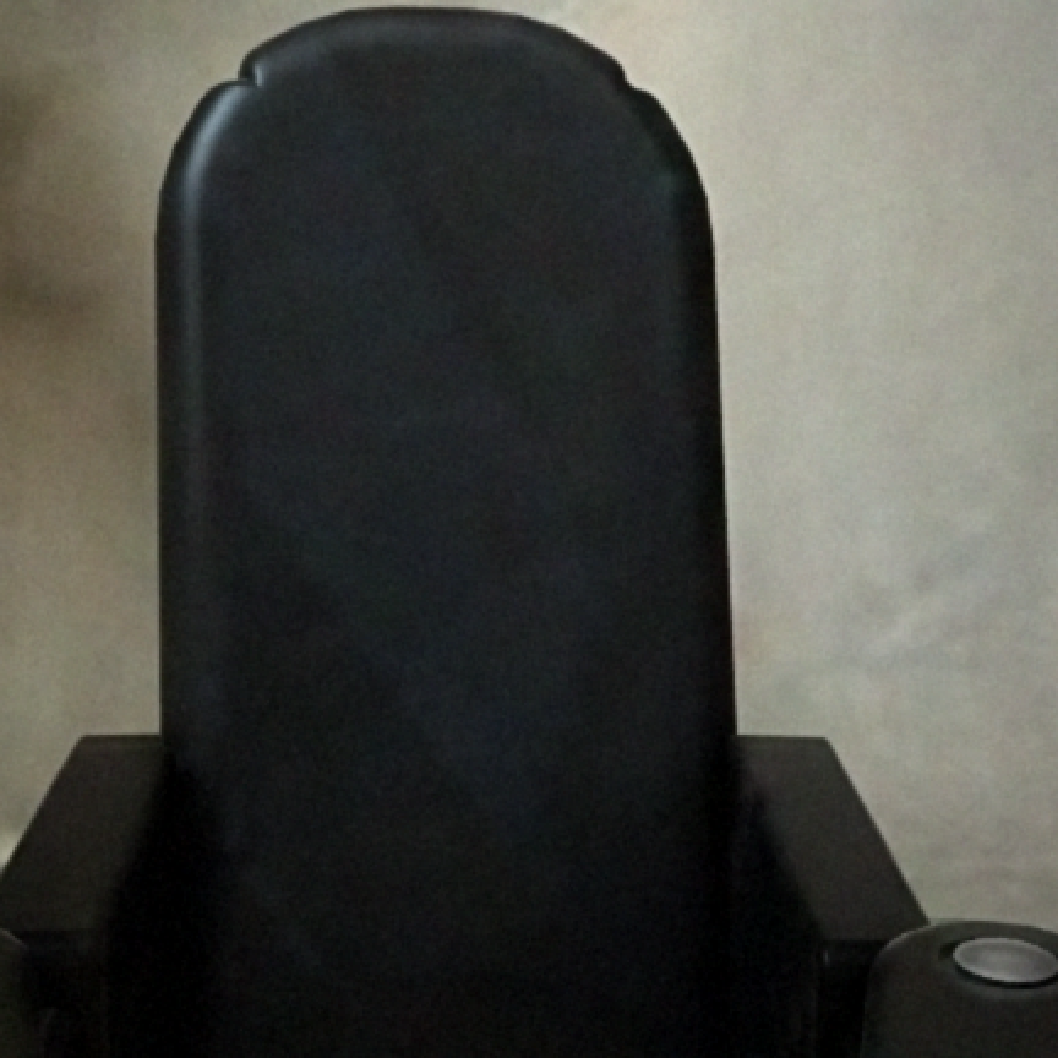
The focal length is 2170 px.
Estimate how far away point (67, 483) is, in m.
0.358
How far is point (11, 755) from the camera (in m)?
0.352
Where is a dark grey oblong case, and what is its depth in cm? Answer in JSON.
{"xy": [461, 204], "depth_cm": 14.3}
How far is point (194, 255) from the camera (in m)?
0.141
